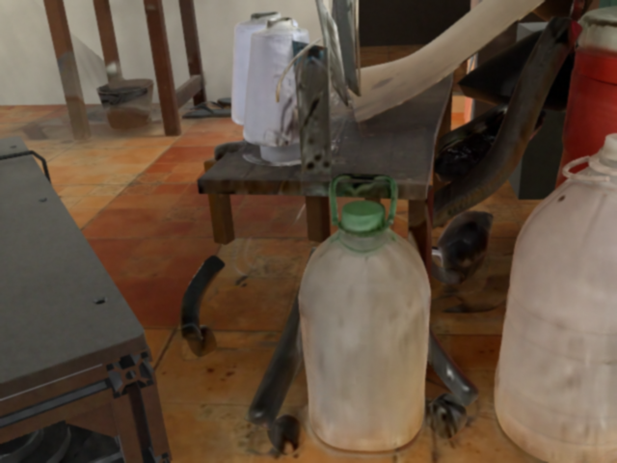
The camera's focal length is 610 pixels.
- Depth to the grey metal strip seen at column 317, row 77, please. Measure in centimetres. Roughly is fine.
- Estimated at 71 centimeters.
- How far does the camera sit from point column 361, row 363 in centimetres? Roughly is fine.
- Point column 361, row 363 sits about 73 centimeters away.
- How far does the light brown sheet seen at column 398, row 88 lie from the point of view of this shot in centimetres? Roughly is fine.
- It's roughly 100 centimeters from the lens.
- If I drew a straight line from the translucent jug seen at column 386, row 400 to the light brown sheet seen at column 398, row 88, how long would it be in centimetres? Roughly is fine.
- Looks like 51 centimeters.
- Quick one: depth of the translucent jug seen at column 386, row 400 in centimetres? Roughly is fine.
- 75 centimeters from the camera.
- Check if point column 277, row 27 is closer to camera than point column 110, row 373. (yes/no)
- No
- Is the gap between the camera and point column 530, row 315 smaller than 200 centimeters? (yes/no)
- Yes
